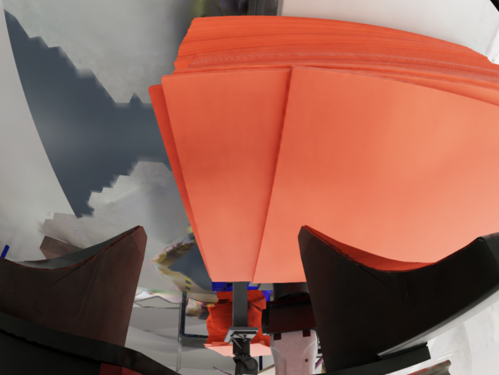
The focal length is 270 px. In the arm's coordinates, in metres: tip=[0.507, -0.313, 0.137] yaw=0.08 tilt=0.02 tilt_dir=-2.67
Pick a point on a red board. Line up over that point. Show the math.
Red board: pixel (233, 118)
Going straight down, the gripper lands at: (223, 175)
Gap right in the picture ≈ 0.006 m
Gap up in the picture ≈ 0.042 m
Picture right, in the arm's axes = (cos(yaw), sin(yaw)) = (cos(0.08), sin(0.08)) = (0.997, 0.080)
Picture up, in the arm's axes = (-sin(yaw), cos(yaw)) = (-0.080, 0.997)
Move = gap right × picture right + gap up × picture up = 0.006 × (0.997, 0.080) + 0.042 × (-0.080, 0.997) = (0.003, 0.042) m
Goal = tip + move = (0.507, -0.313) + (0.003, 0.042) = (0.510, -0.271) m
Length of the move = √(0.003² + 0.042²) = 0.042 m
Already lined up (within 0.02 m)? 0.042 ≥ 0.02, so no
